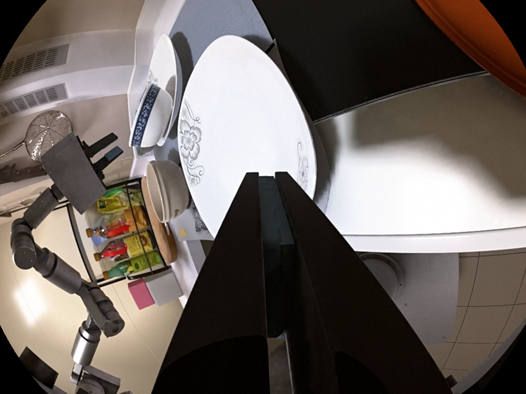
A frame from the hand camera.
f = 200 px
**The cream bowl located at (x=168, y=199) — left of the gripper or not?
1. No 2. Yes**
2

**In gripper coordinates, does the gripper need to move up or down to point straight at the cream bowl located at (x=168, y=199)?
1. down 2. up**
1

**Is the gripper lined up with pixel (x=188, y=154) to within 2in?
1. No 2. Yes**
1

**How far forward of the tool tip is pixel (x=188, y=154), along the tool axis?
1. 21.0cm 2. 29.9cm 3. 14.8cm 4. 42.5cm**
1

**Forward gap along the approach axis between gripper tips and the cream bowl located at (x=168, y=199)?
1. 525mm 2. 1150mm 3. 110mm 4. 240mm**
4

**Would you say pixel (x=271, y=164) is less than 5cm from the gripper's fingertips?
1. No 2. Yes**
1

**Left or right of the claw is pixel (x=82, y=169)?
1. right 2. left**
2

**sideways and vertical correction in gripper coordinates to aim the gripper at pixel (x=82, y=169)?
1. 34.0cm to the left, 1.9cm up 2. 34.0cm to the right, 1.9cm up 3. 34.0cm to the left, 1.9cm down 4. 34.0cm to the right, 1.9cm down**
3

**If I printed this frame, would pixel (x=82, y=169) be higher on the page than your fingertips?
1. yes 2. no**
1

